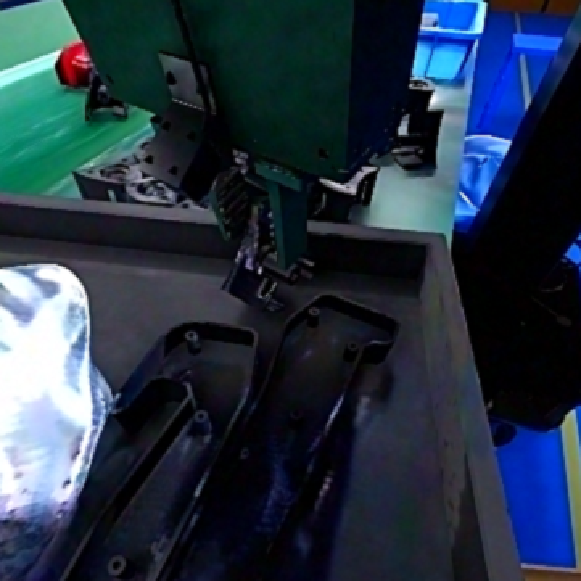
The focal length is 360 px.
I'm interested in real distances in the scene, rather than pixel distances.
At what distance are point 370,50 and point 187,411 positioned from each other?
0.597 ft

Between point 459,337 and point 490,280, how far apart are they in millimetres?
567

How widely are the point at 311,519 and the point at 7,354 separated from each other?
0.18 meters

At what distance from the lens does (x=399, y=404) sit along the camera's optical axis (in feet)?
0.79

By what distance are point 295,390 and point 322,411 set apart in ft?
0.07

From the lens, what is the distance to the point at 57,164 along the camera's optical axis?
19.61 inches

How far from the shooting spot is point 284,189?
199 millimetres

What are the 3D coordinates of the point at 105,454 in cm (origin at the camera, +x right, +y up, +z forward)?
(-11.6, -10.5, 20.0)

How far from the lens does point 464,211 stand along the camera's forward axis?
133.1 centimetres

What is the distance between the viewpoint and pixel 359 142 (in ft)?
0.48

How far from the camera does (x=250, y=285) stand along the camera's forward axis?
0.878 ft

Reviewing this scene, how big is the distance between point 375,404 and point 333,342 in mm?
54

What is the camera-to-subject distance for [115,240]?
1.154 feet

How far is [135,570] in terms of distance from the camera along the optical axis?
0.472 feet

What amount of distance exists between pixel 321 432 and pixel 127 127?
56.6 centimetres

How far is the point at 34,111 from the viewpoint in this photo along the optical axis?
62.9 centimetres

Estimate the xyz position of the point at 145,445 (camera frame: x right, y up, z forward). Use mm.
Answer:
(-92, -101, 206)

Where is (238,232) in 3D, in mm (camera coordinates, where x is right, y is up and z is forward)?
(-39, 33, 269)
